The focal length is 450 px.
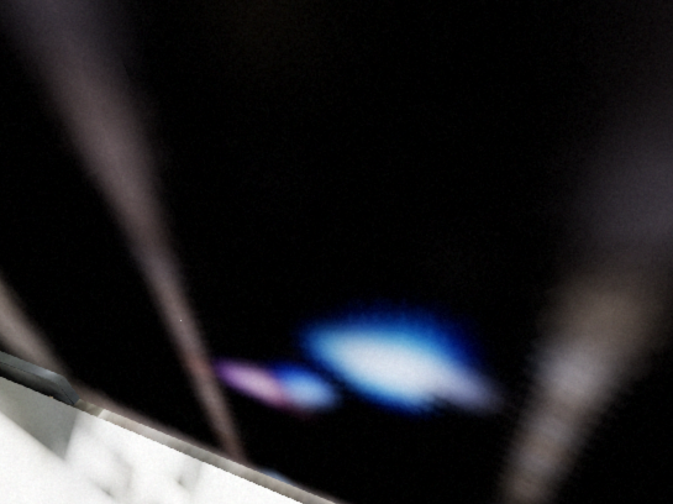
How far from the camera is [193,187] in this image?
1.058 metres

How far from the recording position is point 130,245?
4.305 ft

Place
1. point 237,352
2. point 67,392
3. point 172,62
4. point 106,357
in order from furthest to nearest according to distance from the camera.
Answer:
point 67,392
point 106,357
point 237,352
point 172,62

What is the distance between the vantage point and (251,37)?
769 mm

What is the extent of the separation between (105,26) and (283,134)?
1.326ft

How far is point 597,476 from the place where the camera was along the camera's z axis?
1.169 metres

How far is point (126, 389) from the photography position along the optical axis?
2.068m

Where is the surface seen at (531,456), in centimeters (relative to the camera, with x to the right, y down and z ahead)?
(51.5, 54.0, 122.1)

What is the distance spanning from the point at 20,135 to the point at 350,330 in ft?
3.309

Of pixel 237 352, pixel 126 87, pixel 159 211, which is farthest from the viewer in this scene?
pixel 237 352

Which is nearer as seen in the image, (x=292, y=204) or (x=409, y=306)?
(x=292, y=204)

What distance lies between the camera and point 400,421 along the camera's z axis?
53.48 inches

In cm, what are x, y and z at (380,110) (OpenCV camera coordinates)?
(7.5, -24.0, 76.6)

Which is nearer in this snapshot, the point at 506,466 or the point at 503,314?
the point at 503,314

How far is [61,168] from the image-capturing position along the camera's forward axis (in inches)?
47.48

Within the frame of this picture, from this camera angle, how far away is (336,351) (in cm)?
125.6

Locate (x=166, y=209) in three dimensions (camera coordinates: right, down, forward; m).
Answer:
(-0.434, -0.109, 1.147)

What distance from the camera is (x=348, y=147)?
32.85 inches

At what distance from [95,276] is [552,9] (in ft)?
4.843

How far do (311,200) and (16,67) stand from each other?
2.491ft

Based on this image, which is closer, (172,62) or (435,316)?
(172,62)

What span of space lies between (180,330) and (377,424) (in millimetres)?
709

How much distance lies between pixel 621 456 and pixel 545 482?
0.259m
